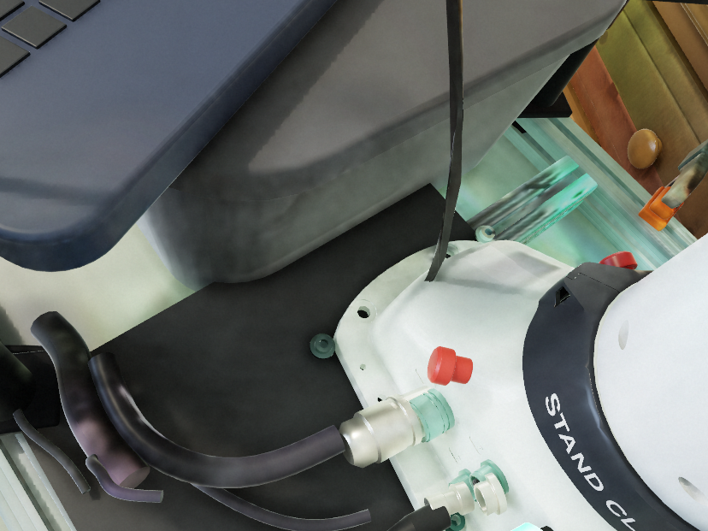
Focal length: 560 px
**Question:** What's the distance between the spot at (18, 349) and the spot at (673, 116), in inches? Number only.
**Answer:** 26.7

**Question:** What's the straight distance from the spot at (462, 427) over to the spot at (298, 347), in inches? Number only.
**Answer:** 4.5

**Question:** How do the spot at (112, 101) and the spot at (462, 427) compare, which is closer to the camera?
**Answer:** spot at (112, 101)

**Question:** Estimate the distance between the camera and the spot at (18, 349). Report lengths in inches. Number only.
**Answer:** 13.4

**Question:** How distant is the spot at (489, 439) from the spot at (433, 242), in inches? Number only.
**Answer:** 6.7

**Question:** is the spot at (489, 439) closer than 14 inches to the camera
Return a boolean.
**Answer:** true

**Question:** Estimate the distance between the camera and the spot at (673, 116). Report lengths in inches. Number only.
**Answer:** 25.3

